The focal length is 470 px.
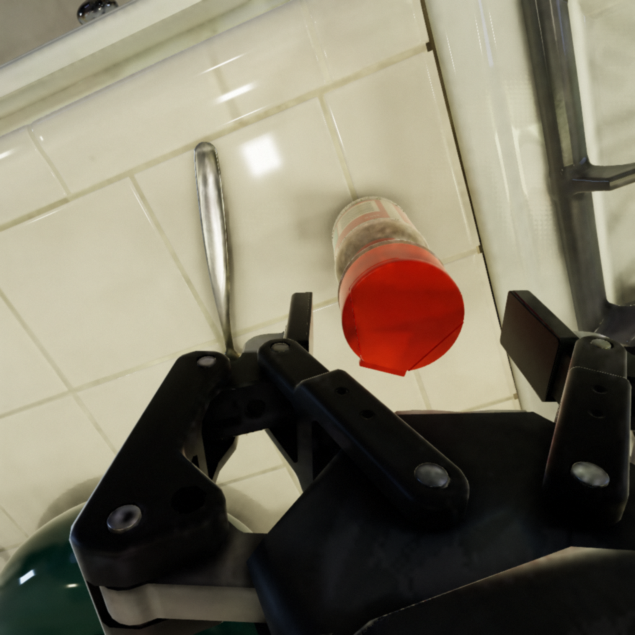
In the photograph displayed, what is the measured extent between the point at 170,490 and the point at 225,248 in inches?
7.92

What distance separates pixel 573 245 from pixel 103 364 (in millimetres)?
302

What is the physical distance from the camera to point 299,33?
22.7 centimetres

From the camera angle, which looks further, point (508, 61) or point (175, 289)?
point (175, 289)

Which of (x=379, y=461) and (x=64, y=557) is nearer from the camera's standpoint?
(x=379, y=461)

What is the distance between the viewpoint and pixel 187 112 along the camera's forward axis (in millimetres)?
244

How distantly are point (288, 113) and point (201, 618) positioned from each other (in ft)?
0.750

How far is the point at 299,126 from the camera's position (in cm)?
24.7

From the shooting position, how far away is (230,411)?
119 mm

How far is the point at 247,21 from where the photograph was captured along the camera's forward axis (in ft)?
0.748

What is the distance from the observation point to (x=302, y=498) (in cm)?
8.2

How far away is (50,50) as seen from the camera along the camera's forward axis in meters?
0.284

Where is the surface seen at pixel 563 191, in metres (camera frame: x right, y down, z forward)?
(0.136, -0.069, 0.259)

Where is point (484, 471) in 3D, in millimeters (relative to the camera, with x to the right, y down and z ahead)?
(30, 28, 85)

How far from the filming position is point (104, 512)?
0.075 metres

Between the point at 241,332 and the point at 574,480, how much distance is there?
24.2 centimetres

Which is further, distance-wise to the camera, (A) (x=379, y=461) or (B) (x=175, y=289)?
(B) (x=175, y=289)
